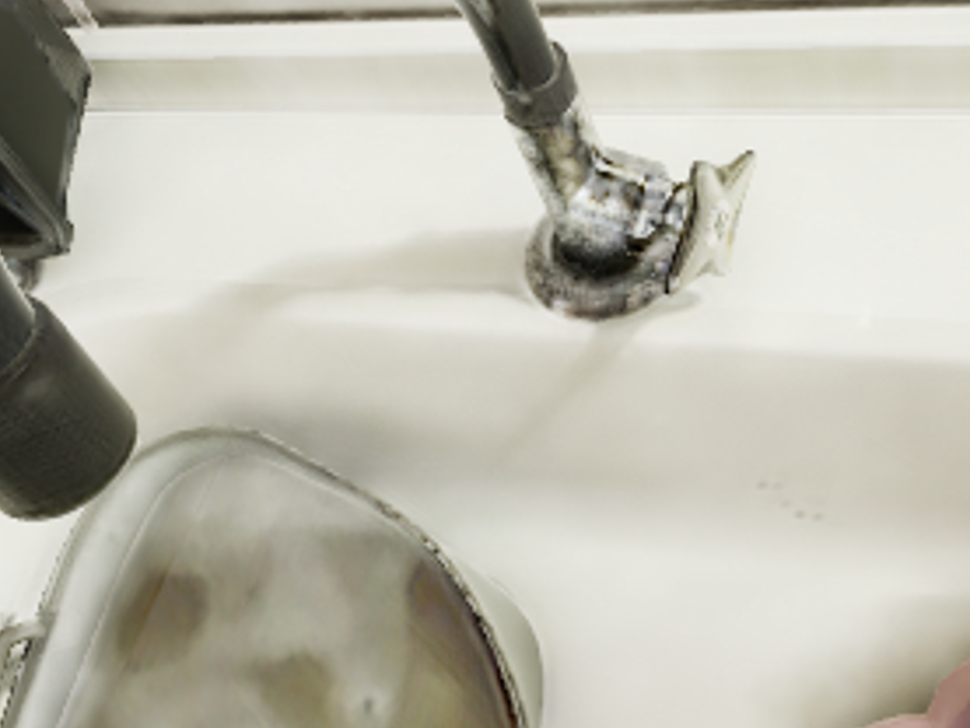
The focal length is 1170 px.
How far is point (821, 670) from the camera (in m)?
0.39
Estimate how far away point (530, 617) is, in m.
0.42
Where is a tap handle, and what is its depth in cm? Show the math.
Location: (698, 239)
Opposite edges: (658, 211), (735, 229)
Span in pixels = sqrt((735 - 658)**2 + (229 - 211)**2) = 79 px
Real span ~ 2.3 cm
Depth = focal length * real span / span in pixels = 1170 * 2.3 / 79 = 34.1 cm
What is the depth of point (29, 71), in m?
0.42
